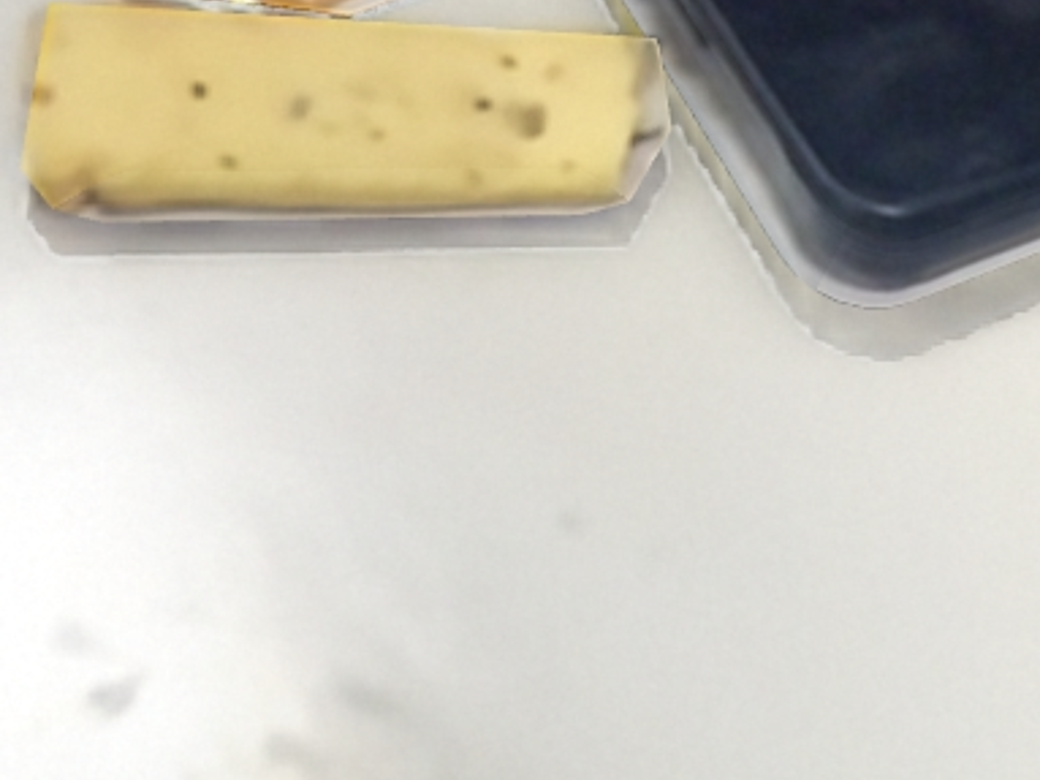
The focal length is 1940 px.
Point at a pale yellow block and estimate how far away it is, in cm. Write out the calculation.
Location: (446, 145)
Edges: (30, 109), (662, 146)
Size in pixels = sqrt((662 - 30)^2 + (146 - 109)^2) = 633 px
True size ≈ 6.8 cm
Depth = focal length * true size / size in pixels = 1940 * 6.8 / 633 = 20.8 cm
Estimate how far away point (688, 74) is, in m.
0.225
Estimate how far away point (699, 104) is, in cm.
22.5
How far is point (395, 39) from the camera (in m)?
0.214
